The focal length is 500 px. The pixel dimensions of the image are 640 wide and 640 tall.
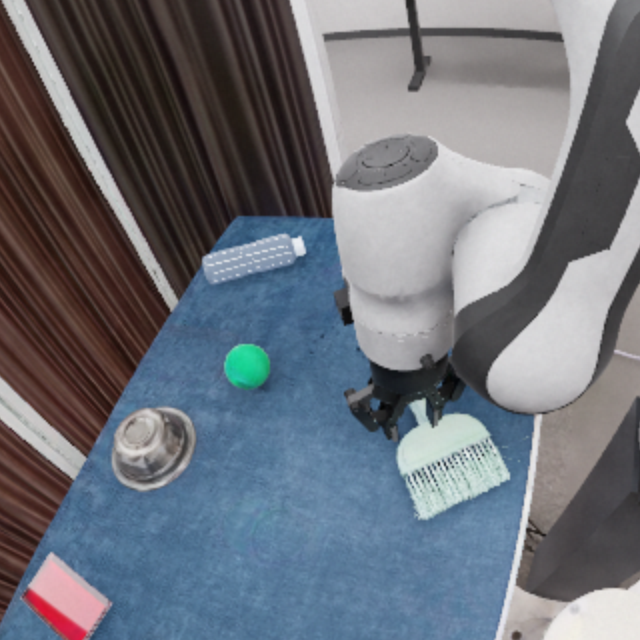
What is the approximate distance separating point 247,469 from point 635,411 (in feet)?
1.724

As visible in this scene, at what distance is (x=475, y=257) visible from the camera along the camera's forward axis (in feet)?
0.964

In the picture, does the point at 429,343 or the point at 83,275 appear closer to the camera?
the point at 429,343

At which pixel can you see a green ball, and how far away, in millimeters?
(247, 369), 657 millimeters

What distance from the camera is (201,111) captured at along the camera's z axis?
83.0 centimetres

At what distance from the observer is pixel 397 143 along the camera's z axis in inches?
12.29

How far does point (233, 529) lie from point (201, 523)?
0.045 meters

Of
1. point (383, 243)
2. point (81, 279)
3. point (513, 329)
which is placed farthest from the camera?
point (81, 279)

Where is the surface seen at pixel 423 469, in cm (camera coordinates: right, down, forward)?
(12.7, 17.8, 57.2)

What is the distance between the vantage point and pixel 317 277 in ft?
2.739

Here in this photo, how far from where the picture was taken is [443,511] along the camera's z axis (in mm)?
531

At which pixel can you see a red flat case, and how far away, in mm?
(49, 595), 510 mm

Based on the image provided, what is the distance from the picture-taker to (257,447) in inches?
24.98

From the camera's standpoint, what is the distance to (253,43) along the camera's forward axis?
717 mm

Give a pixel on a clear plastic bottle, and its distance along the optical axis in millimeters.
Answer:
(257,257), 830 millimeters

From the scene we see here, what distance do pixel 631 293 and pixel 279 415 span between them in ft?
1.683

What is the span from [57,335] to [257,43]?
0.632 meters

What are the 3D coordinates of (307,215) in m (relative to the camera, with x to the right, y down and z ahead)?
(-0.025, -0.211, 0.980)

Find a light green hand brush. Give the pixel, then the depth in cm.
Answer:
(463, 429), 58.7 cm

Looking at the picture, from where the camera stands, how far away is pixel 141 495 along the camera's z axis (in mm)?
611

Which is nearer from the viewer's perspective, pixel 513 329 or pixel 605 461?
pixel 513 329
